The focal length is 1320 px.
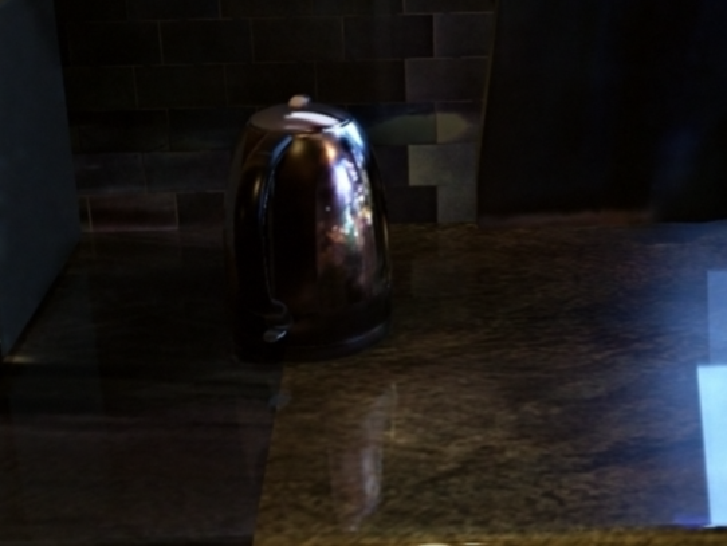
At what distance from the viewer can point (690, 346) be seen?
1164 millimetres

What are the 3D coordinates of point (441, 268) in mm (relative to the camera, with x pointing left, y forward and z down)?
(-81, 1358, -4)

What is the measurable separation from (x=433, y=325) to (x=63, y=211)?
0.412 metres

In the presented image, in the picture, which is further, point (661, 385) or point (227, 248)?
point (227, 248)

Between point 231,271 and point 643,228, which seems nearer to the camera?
point 231,271

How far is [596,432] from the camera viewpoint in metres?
1.029

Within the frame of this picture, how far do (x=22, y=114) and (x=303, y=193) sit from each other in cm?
29.9

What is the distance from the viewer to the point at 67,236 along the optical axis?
1.377 m

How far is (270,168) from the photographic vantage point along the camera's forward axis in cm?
107.3

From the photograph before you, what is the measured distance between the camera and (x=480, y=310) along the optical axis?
49.46 inches

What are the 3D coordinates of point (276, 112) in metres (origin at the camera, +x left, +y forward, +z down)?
(0.075, 1.146, -0.140)

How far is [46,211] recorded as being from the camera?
4.261ft

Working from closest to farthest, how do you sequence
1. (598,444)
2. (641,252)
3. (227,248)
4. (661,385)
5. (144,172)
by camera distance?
(598,444) < (661,385) < (227,248) < (641,252) < (144,172)

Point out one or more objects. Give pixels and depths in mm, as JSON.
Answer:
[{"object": "metal kettle", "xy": [282, 235], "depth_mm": 1117}]

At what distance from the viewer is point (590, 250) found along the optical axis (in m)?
1.391

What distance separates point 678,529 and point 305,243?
39.8cm

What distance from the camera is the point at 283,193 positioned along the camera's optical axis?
1.109 meters

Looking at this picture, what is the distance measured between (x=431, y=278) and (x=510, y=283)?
0.081 metres
